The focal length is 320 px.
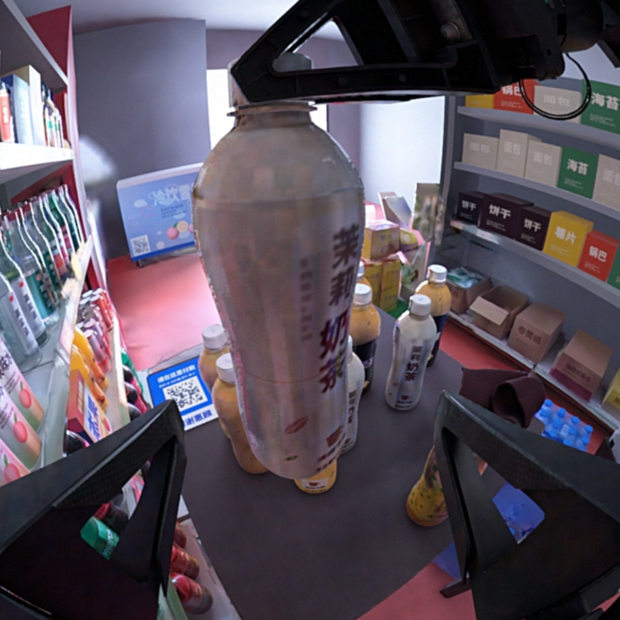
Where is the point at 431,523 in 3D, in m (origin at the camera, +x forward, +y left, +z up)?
(0.329, -0.159, -0.279)

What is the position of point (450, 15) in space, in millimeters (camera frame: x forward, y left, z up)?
(62, -44, 93)

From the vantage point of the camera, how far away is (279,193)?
86 millimetres

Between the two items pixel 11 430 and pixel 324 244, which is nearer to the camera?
pixel 324 244

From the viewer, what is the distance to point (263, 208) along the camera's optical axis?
87 mm

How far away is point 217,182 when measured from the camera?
3.54 inches

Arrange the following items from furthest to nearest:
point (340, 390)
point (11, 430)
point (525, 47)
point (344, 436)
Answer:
point (11, 430) → point (344, 436) → point (340, 390) → point (525, 47)

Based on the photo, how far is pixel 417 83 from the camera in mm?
86

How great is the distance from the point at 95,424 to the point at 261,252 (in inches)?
31.15

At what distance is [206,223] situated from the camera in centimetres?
9.7

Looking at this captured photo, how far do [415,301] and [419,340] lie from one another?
0.185 feet

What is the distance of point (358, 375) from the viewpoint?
37.5 cm

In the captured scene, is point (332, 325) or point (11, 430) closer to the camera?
point (332, 325)

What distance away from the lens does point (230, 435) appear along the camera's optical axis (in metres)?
0.387

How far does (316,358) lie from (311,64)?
111 mm

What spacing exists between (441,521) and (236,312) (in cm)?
41.6

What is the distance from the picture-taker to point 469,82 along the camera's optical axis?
8.1cm

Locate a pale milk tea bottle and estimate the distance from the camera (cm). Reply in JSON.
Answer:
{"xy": [283, 181], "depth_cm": 8.6}
